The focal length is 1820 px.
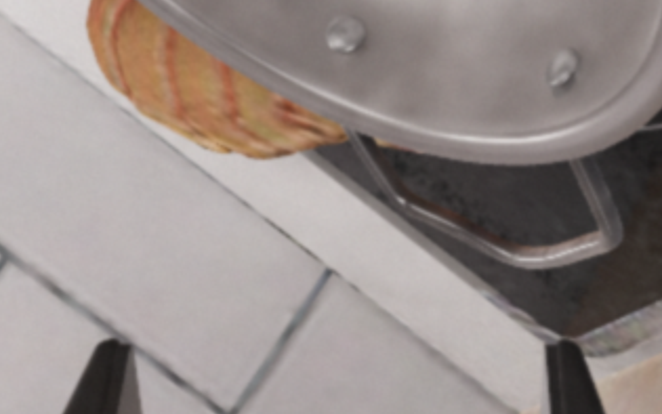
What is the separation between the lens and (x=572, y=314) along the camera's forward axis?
301mm

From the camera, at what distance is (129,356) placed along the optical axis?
0.16 metres

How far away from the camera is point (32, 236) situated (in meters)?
0.33

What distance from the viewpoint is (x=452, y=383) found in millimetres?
349

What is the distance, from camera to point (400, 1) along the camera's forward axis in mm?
232

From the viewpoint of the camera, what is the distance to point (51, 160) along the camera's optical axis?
0.33 metres

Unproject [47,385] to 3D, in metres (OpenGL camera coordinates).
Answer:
(-0.050, -0.031, -0.321)

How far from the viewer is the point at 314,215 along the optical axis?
33.3 cm

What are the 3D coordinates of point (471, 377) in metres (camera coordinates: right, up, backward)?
(0.027, -0.033, -0.351)

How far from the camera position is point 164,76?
26.9 cm

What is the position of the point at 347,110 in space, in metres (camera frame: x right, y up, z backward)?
(0.002, 0.012, -0.231)

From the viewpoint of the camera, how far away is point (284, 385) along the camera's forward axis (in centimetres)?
33.7
